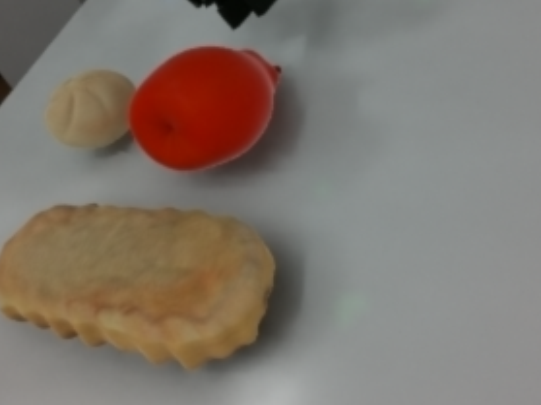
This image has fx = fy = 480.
- Of the beige round food near (68, 121) and the red pear shaped fruit near (208, 101), which has the smaller depth?
- The red pear shaped fruit
- Quick one: depth of the bread near (61, 272)?
- 8.0 in
- Tell me the distance from the viewpoint to the spot at pixel (64, 241).
- 8.5 in
- What's the distance to the spot at pixel (92, 181) from the camera position?
- 11.9 in
- closest to cam between the spot at pixel (412, 123) and the spot at pixel (371, 289)?
- The spot at pixel (371, 289)
- What's the range from the camera to the spot at pixel (497, 283)?
- 7.3 in
- Say how far the beige round food near (68, 121) is from the red pear shaped fruit near (208, 101).
- 4.6 in
